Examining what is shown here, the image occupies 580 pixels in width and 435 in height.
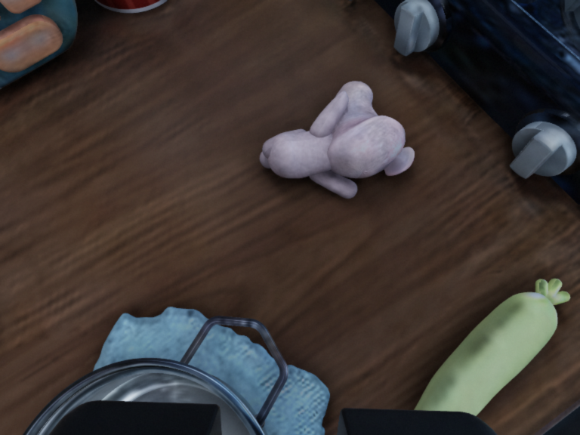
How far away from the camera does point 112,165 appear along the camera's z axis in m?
0.198

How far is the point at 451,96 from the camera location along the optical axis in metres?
0.206

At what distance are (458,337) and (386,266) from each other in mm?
46

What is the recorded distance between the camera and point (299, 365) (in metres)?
0.167

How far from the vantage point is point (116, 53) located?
0.717 ft

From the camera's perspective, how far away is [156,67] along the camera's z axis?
0.215m

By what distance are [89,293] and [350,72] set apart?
0.187 metres

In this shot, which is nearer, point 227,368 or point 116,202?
point 227,368

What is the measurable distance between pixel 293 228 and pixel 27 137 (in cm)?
16.1

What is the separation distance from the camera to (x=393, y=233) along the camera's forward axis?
0.604 ft

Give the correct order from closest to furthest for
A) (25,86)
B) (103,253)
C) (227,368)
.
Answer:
(227,368)
(103,253)
(25,86)

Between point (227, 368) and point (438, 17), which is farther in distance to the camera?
point (438, 17)

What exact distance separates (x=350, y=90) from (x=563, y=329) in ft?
0.507

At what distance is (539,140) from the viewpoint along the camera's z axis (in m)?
0.164

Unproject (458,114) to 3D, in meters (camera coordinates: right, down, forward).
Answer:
(0.095, -0.058, 0.202)

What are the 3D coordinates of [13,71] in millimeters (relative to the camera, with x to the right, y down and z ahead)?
(-149, -79, 192)

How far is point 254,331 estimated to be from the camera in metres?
0.172
